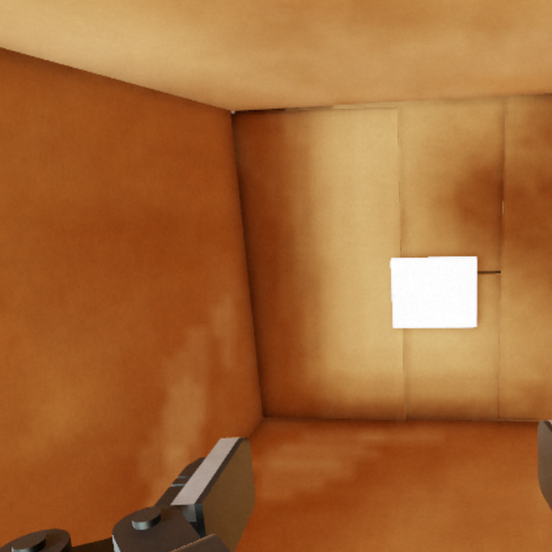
So which is further, the surface at (385, 249) or the surface at (260, 551)? Answer in JSON. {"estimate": "surface at (385, 249)"}
Can you tell if the surface at (132, 183) is more than 64 centimetres away from the camera? Answer in JSON. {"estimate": false}
which is nearer, the surface at (325, 366) or the surface at (1, 313)
Answer in JSON. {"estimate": "surface at (1, 313)"}
The surface at (365, 144) is how far from the camera (centimeters)? Answer in JSON. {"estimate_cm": 39.1}
Distance of the surface at (414, 156) from the lens (centimeters)? Answer in JSON. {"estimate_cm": 38.2}
